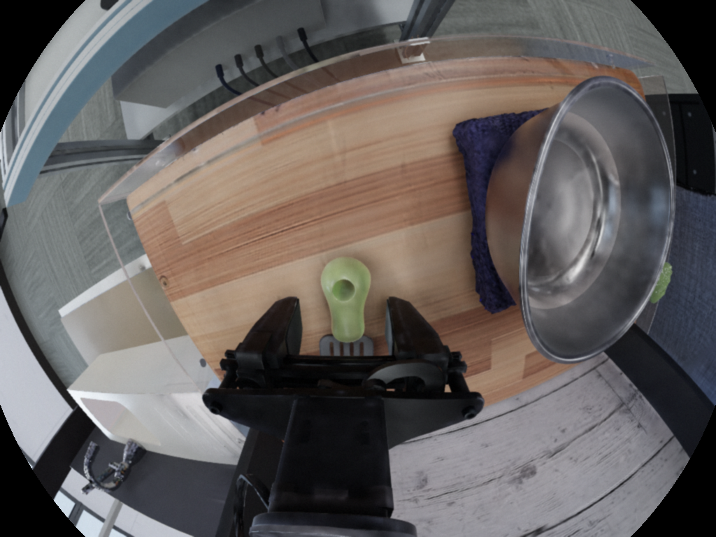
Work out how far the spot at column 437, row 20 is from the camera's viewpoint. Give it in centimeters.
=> Approximately 27cm.
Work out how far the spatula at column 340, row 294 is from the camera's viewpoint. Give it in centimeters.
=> Approximately 12cm.
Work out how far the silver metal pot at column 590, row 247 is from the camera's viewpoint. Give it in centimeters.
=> Approximately 11cm.
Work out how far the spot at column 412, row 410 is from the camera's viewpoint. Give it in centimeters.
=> Approximately 8cm.
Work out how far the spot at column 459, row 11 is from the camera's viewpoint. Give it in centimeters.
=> Approximately 43cm.
